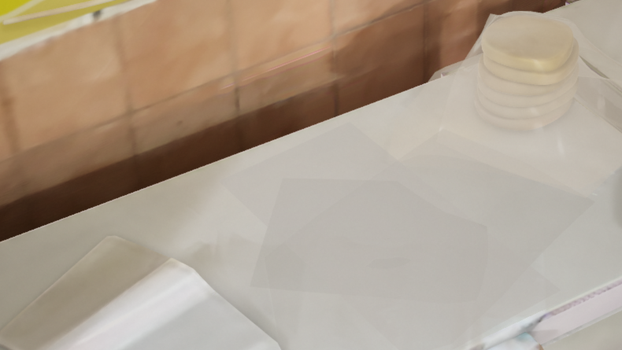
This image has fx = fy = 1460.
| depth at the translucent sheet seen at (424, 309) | 2.02 metres |
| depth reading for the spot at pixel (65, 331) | 2.04 metres |
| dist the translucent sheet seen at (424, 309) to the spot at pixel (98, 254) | 0.50 metres |
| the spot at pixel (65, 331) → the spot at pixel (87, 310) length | 0.05 metres |
